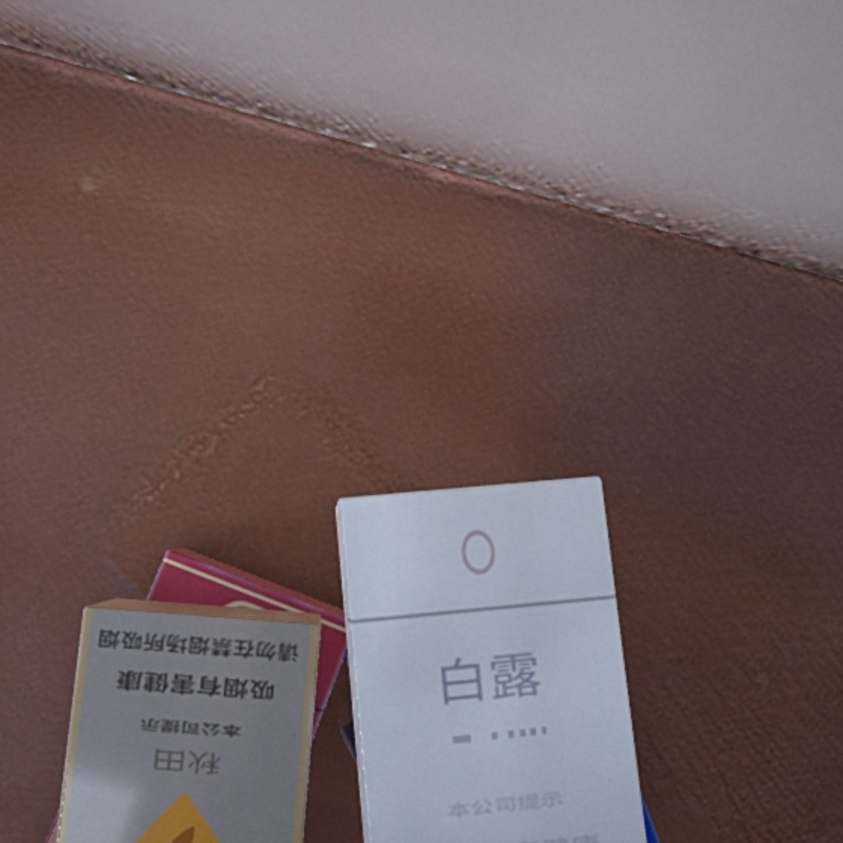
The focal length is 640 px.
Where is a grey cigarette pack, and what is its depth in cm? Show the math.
Position in the image: (160, 720)
Endpoints: (60, 803), (303, 824)
Apparent size = √((303 - 60)² + (824 - 803)²) = 244 px
Real size ≈ 5.5 cm
Distance = focal length × real size / apparent size = 640 × 5.5 / 244 = 14.4 cm
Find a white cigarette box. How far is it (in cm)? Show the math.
Position in the image: (509, 636)
Endpoints: (354, 728), (627, 694)
Apparent size = √((627 - 354)² + (728 - 694)²) = 275 px
Real size ≈ 5.5 cm
Distance = focal length × real size / apparent size = 640 × 5.5 / 275 = 12.8 cm
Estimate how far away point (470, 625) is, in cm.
12.9
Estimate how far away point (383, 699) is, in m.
0.13
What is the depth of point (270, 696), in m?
0.15
